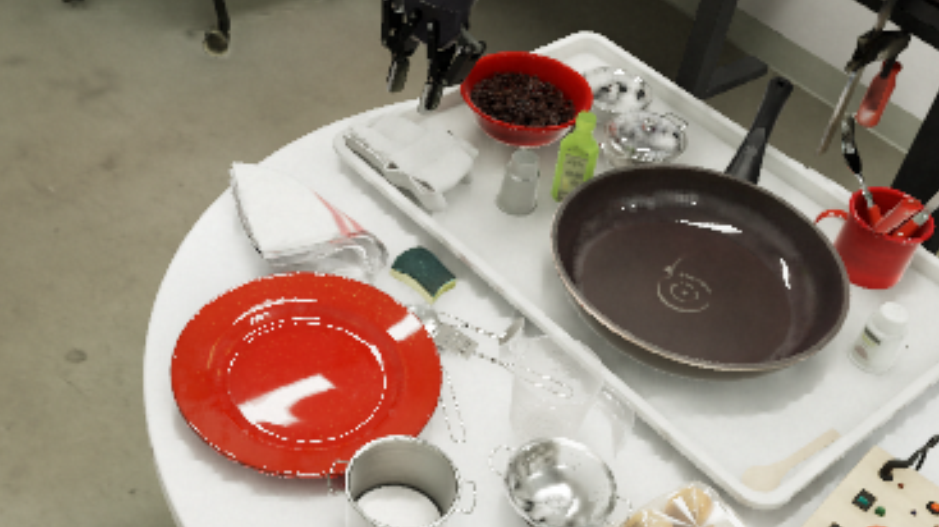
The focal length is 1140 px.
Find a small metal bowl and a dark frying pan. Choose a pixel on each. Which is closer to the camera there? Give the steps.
Small metal bowl: at (541, 487), depth ≈ 102.3 cm
Dark frying pan: at (651, 292), depth ≈ 121.5 cm
Comparison: 102.3 < 121.5
Answer: small metal bowl
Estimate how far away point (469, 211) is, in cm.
129.2
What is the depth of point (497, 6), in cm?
304.4
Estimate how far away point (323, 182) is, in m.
1.31
